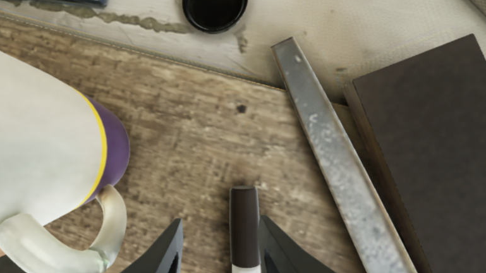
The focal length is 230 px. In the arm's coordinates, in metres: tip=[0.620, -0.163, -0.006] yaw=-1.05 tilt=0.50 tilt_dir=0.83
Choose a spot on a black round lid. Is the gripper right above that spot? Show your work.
Black round lid: at (225, 1)
Where the gripper would land: (227, 210)
Error right in the image ≈ -0.003 m
Error up in the image ≈ 0.143 m
Image right, in the arm's axes = (cos(yaw), sin(yaw)) = (cos(-1.05), sin(-1.05)) = (0.498, -0.867)
Image up, in the arm's axes = (-sin(yaw), cos(yaw)) = (0.867, 0.498)
Move = error right · image right + error up · image up = -0.003 · (0.498, -0.867) + 0.143 · (0.867, 0.498) = (0.122, 0.074) m
New position = tip + move = (0.620, -0.163) + (0.122, 0.074) = (0.742, -0.089) m
Length of the move = √(0.122² + 0.074²) = 0.143 m
Lined up (within 0.02 m)? 0.143 ≥ 0.02, so no
